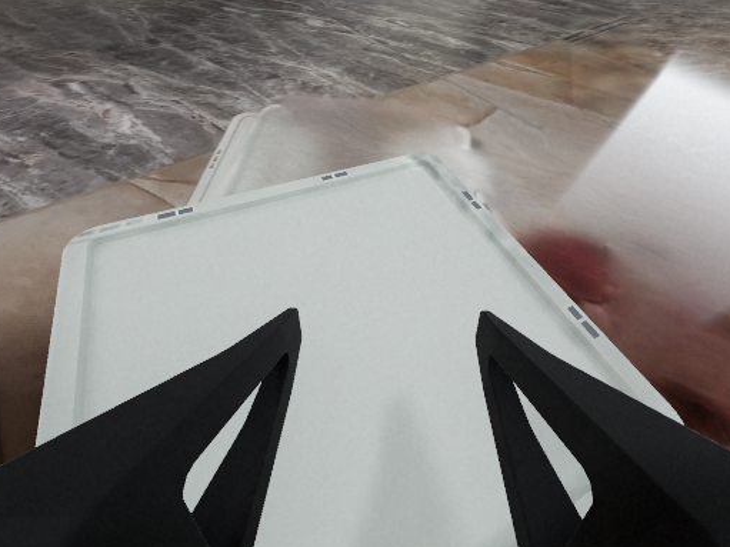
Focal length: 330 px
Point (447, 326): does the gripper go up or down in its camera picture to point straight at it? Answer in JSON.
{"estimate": "down"}
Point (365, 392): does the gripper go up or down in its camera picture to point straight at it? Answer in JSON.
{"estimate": "down"}
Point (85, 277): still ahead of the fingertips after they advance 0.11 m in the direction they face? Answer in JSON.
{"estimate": false}
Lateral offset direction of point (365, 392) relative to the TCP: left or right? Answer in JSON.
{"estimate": "left"}
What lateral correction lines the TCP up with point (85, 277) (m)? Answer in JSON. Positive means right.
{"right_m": -0.178}
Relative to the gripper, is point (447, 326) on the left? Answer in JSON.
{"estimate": false}
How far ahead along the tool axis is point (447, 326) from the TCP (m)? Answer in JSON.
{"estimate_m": 0.062}
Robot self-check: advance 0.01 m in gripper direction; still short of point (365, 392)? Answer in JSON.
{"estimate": true}
